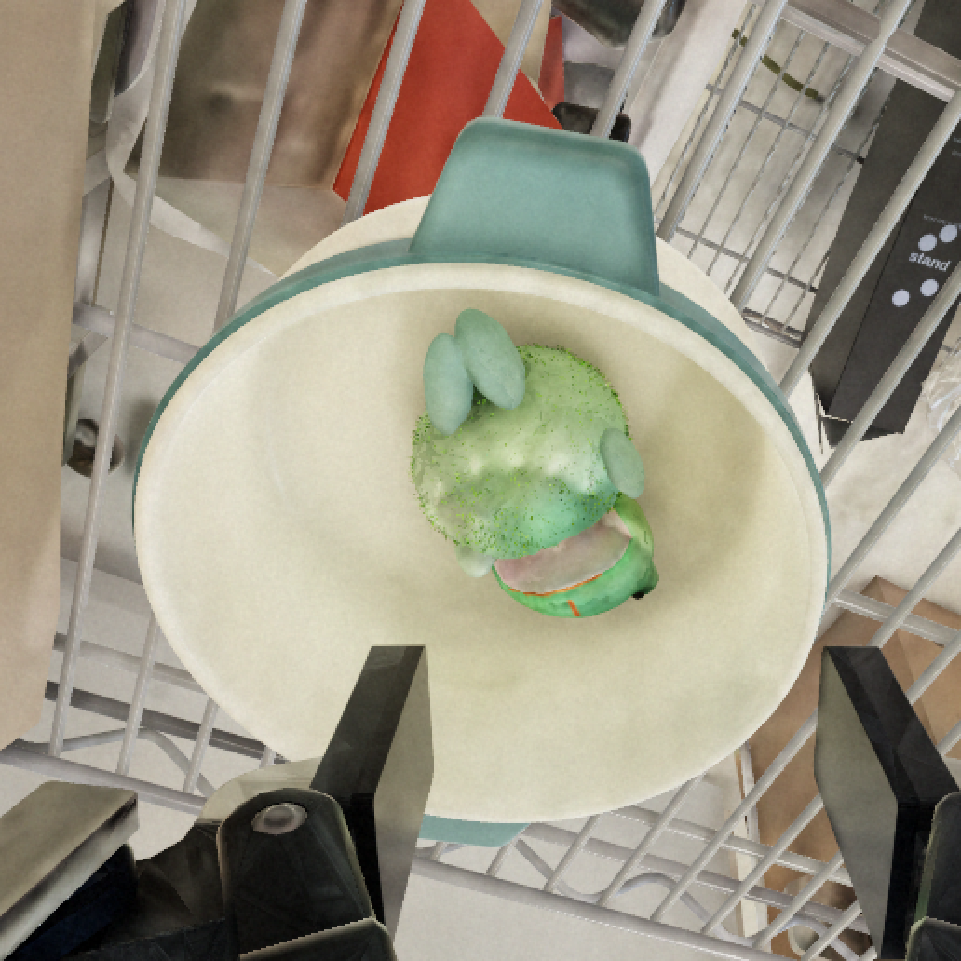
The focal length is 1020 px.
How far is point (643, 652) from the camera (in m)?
0.248
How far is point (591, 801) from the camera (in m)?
0.221
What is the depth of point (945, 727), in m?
0.997
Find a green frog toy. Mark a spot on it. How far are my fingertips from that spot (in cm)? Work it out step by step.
Where the fingertips would meet: at (623, 694), depth ~ 14.8 cm
Green frog toy: at (509, 433), depth ~ 20.1 cm
Forward = object depth - fingertip depth = 20.1 - 14.8 = 5.3 cm
Right of the fingertips ~ -2.1 cm
Down from the fingertips ~ -4.3 cm
Total distance = sqrt(forward**2 + right**2 + down**2) = sqrt(5.3**2 + (-2.1)**2 + (-4.3)**2) = 7.1 cm
